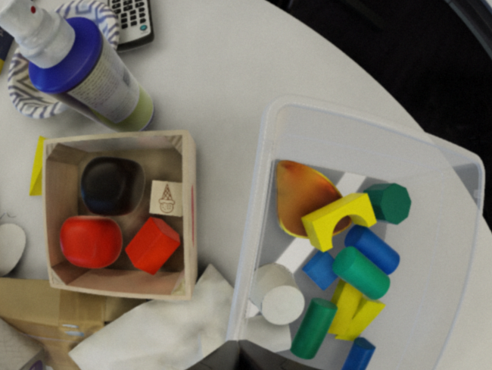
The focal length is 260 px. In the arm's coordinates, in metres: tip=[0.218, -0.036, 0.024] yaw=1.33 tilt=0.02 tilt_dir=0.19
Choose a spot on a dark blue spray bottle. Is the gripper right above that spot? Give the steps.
Dark blue spray bottle: at (94, 62)
Going straight down, the gripper lands at: (233, 308)
Offset right in the picture: about -0.074 m
Offset up in the picture: about 0.135 m
Picture right, in the arm's axes = (cos(yaw), sin(yaw)) = (cos(1.33), sin(1.33)) = (0.238, 0.971)
Picture up, in the arm's axes = (-sin(yaw), cos(yaw)) = (-0.971, 0.238)
Move = offset right * picture right + offset up * picture up = -0.074 * (0.238, 0.971) + 0.135 * (-0.971, 0.238) = (-0.149, -0.040) m
New position = tip + move = (0.218, -0.036) + (-0.149, -0.040) = (0.069, -0.076) m
Distance to move = sqrt((-0.149)^2 + (-0.040)^2) = 0.154 m
Lined up (within 0.02 m)? 0.154 >= 0.02, so no
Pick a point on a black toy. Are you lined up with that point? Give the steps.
Black toy: at (122, 186)
Going straight down, the gripper lands at: (233, 308)
Offset right in the picture: about -0.085 m
Offset up in the picture: about 0.070 m
Picture right, in the arm's axes = (cos(yaw), sin(yaw)) = (cos(1.33), sin(1.33)) = (0.238, 0.971)
Picture up, in the arm's axes = (-sin(yaw), cos(yaw)) = (-0.971, 0.238)
Move = offset right * picture right + offset up * picture up = -0.085 * (0.238, 0.971) + 0.070 * (-0.971, 0.238) = (-0.088, -0.066) m
New position = tip + move = (0.218, -0.036) + (-0.088, -0.066) = (0.130, -0.102) m
Distance to move = sqrt((-0.088)^2 + (-0.066)^2) = 0.110 m
Lined up (within 0.02 m)? 0.110 >= 0.02, so no
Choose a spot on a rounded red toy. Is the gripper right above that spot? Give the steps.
Rounded red toy: at (79, 249)
Going straight down, the gripper lands at: (233, 308)
Offset right in the picture: about -0.128 m
Offset up in the picture: about 0.017 m
Picture right, in the arm's axes = (cos(yaw), sin(yaw)) = (cos(1.33), sin(1.33)) = (0.238, 0.971)
Picture up, in the arm's axes = (-sin(yaw), cos(yaw)) = (-0.971, 0.238)
Move = offset right * picture right + offset up * picture up = -0.128 * (0.238, 0.971) + 0.017 * (-0.971, 0.238) = (-0.047, -0.120) m
New position = tip + move = (0.218, -0.036) + (-0.047, -0.120) = (0.171, -0.156) m
Distance to move = sqrt((-0.047)^2 + (-0.120)^2) = 0.129 m
Lined up (within 0.02 m)? 0.129 >= 0.02, so no
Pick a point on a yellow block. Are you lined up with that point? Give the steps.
Yellow block: at (316, 225)
Going straight down, the gripper lands at: (233, 308)
Offset right in the picture: about 0.072 m
Offset up in the picture: about 0.037 m
Picture right, in the arm's axes = (cos(yaw), sin(yaw)) = (cos(1.33), sin(1.33)) = (0.238, 0.971)
Picture up, in the arm's axes = (-sin(yaw), cos(yaw)) = (-0.971, 0.238)
Move = offset right * picture right + offset up * picture up = 0.072 * (0.238, 0.971) + 0.037 * (-0.971, 0.238) = (-0.019, 0.079) m
New position = tip + move = (0.218, -0.036) + (-0.019, 0.079) = (0.199, 0.043) m
Distance to move = sqrt((-0.019)^2 + 0.079^2) = 0.081 m
Lined up (within 0.02 m)? 0.081 >= 0.02, so no
